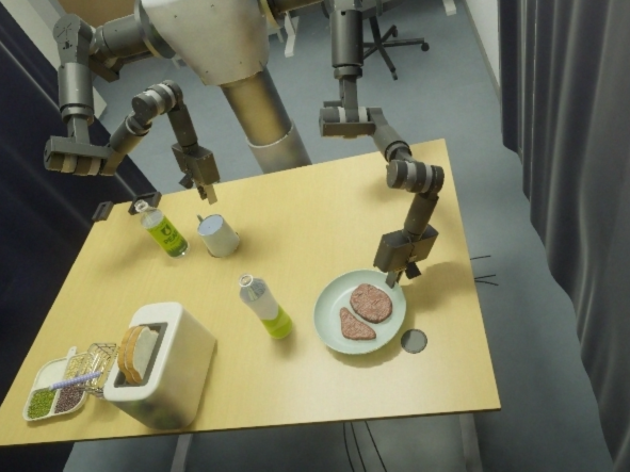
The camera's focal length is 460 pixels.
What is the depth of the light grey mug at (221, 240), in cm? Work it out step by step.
Physical size ≈ 12.4 cm
Edge pixels: (205, 218), (231, 253)
Apparent size = √((231 − 205)² + (253 − 218)²) = 44 px
Distance = focal length × physical size / apparent size = 460 × 12.4 / 44 = 129.6 cm
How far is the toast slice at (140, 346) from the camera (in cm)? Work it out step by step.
Physical size ≈ 9.5 cm
Edge pixels: (131, 372), (148, 326)
Apparent size = √((148 − 131)² + (372 − 326)²) = 49 px
Distance = focal length × physical size / apparent size = 460 × 9.5 / 49 = 89.2 cm
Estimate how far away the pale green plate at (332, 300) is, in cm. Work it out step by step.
Physical size ≈ 21.3 cm
Edge pixels: (313, 311), (405, 311)
Apparent size = 405 − 313 = 92 px
Distance = focal length × physical size / apparent size = 460 × 21.3 / 92 = 106.5 cm
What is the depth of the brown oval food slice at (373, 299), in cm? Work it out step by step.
Physical size ≈ 8.3 cm
Edge pixels: (360, 317), (382, 289)
Apparent size = √((382 − 360)² + (317 − 289)²) = 36 px
Distance = focal length × physical size / apparent size = 460 × 8.3 / 36 = 106.1 cm
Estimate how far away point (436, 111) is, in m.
2.738
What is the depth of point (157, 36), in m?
1.299
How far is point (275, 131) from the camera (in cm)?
150.8
